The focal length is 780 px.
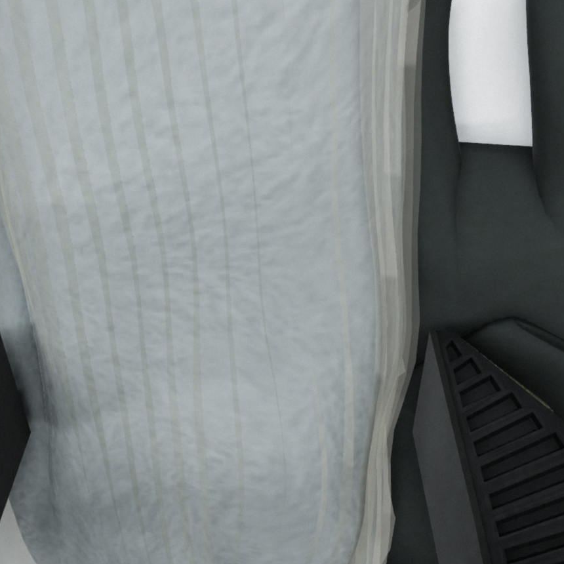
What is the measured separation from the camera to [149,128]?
0.12m

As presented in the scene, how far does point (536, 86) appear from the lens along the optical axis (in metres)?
0.12

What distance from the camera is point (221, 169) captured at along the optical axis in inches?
4.62

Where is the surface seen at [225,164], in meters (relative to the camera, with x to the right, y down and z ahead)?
(-0.009, -0.018, 0.117)

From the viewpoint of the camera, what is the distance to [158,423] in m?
0.14

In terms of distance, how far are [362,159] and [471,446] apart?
0.05 m

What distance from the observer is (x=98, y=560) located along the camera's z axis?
0.16 metres

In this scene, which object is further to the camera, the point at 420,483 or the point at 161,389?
the point at 420,483

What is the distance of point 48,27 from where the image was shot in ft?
0.39

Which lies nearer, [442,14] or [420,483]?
[442,14]

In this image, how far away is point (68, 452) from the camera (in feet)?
0.48

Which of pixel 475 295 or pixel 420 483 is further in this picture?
pixel 420 483

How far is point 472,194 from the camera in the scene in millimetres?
137

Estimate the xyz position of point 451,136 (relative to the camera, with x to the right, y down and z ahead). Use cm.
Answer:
(2.9, -2.5, 13.5)

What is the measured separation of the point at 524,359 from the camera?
140 mm

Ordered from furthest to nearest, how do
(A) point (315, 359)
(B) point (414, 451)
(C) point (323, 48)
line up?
(B) point (414, 451)
(A) point (315, 359)
(C) point (323, 48)

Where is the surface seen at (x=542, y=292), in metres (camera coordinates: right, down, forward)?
(0.046, 0.002, 0.137)

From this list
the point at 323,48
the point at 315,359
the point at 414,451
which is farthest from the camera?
the point at 414,451

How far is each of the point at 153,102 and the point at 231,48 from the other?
14 millimetres

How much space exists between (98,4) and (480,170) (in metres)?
0.07

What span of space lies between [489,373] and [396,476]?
0.05 metres

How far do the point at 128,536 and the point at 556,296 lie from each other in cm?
9.5
